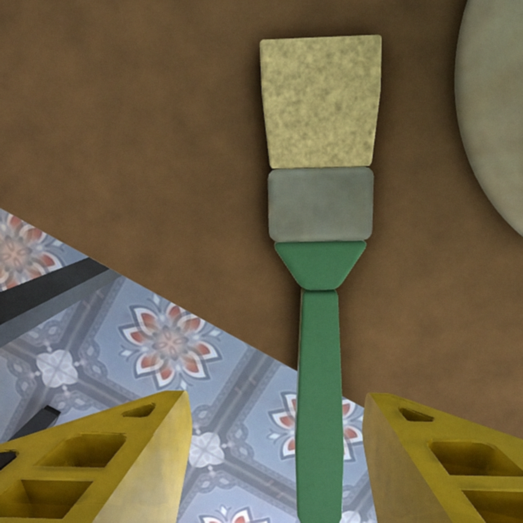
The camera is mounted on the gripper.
The TCP reaches the paint brush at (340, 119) after a tool-frame translation of 2.2 cm to the right, 5.4 cm up and 8.8 cm forward.
The approach depth from the fingertips to the spot at (440, 29) is about 10.7 cm.
The horizontal and vertical correction to target the spot at (59, 226) is 9.4 cm to the left and 1.0 cm up.
To line the gripper up with the spot at (388, 27), it needs to move 4.0 cm to the right.
Compared with the jaws, the spot at (440, 29) is off to the right.
The spot at (59, 226) lies ahead of the gripper tips, along the gripper axis, by 8.8 cm.
